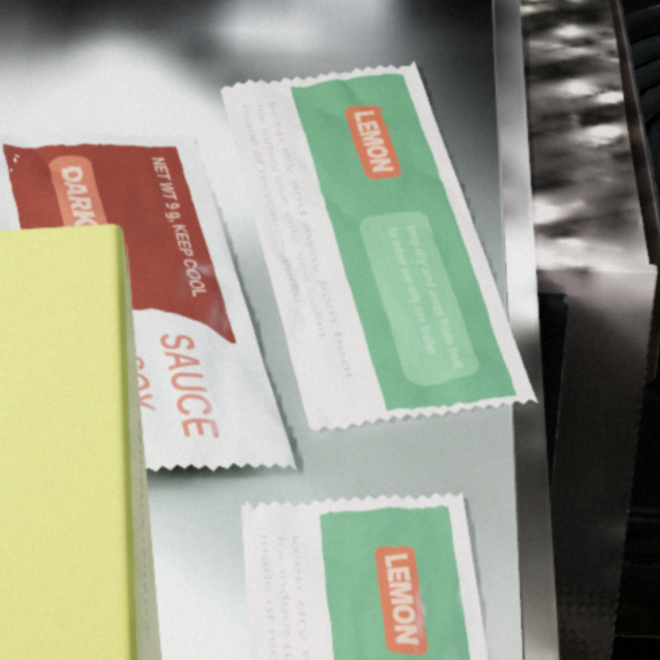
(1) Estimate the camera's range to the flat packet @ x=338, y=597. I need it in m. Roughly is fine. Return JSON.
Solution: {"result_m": 0.36}
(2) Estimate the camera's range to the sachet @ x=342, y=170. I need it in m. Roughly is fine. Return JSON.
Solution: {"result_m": 0.43}
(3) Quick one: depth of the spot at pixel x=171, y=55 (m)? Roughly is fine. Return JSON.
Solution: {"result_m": 0.46}
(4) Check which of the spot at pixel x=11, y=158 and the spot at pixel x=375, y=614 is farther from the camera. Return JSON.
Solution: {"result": "spot at pixel x=11, y=158"}
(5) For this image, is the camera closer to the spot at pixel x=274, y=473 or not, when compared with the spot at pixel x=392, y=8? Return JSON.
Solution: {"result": true}
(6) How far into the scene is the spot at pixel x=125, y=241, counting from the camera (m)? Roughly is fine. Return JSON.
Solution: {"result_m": 0.41}
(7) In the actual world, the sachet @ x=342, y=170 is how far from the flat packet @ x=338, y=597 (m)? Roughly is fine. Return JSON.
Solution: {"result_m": 0.10}
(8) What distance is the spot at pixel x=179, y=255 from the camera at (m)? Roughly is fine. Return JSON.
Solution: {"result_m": 0.41}
